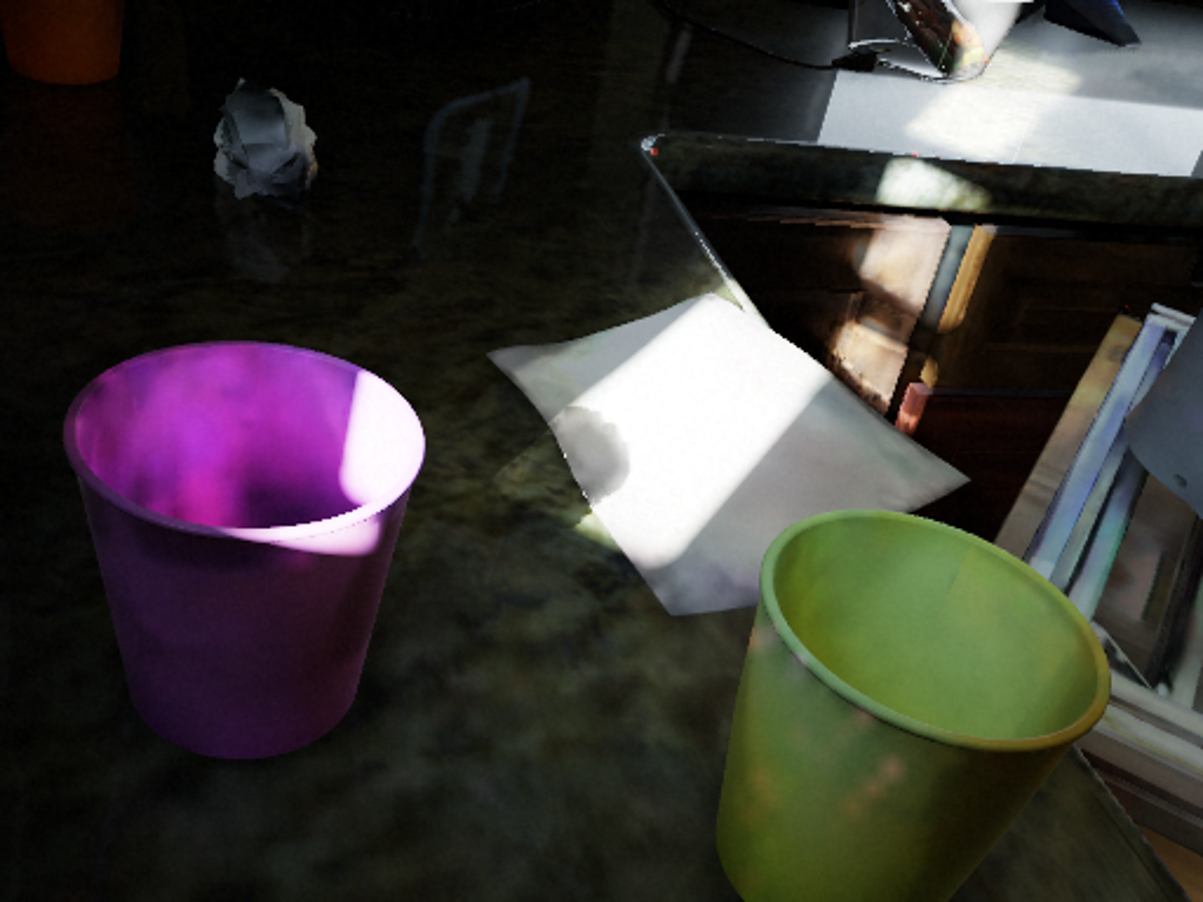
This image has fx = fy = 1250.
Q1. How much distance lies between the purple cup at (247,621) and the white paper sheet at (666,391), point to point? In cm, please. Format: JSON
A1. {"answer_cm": 26.4}

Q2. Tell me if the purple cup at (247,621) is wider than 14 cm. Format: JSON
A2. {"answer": false}

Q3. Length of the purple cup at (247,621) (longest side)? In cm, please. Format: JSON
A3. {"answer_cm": 10.8}

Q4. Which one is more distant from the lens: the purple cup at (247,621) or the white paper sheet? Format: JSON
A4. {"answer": "white paper sheet"}

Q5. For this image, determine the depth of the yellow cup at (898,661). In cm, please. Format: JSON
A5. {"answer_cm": 33.3}

